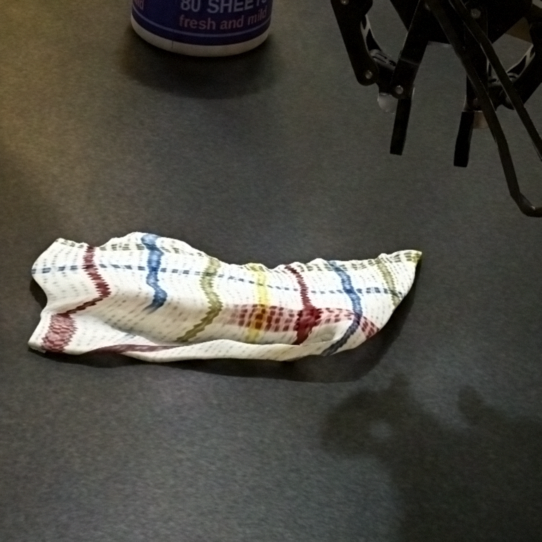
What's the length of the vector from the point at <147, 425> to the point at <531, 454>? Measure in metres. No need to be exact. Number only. 0.2
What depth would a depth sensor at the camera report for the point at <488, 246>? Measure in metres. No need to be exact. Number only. 1.4
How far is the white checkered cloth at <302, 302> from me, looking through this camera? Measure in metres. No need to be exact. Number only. 1.2
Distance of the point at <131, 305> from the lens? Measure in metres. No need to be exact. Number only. 1.2
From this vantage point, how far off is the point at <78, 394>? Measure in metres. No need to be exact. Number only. 1.2
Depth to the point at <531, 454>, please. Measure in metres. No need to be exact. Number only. 1.2
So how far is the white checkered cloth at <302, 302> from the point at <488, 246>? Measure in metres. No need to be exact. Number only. 0.2
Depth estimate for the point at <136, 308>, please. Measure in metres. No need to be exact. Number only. 1.2
